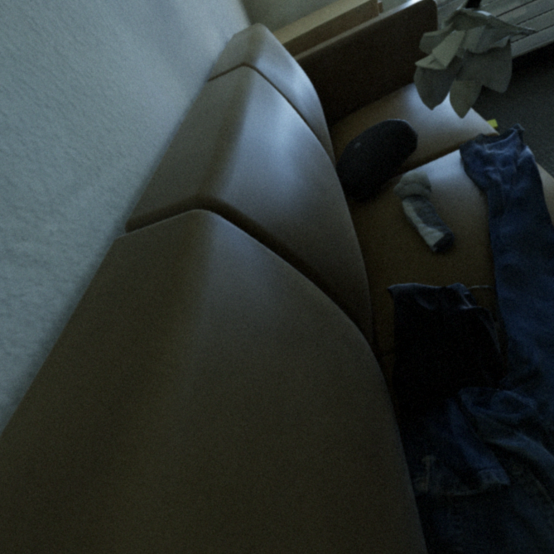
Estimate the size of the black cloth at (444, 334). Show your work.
Actual size ≈ 17.0 cm
Endpoints: (442, 286), (448, 398)
Size in the image = sqrt((448 - 442)^2 + (398 - 286)^2) = 112 px
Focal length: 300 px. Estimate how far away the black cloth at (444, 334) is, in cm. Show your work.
Distance from the camera = focal length * actual size / size in the image = 300 * 17.0 / 112 = 45.5 cm
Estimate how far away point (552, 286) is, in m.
0.516
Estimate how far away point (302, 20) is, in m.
1.496
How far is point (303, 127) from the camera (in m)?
0.711
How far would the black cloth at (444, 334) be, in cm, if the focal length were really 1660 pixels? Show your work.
Distance from the camera = focal length * actual size / size in the image = 1660 * 17.0 / 112 = 252.0 cm
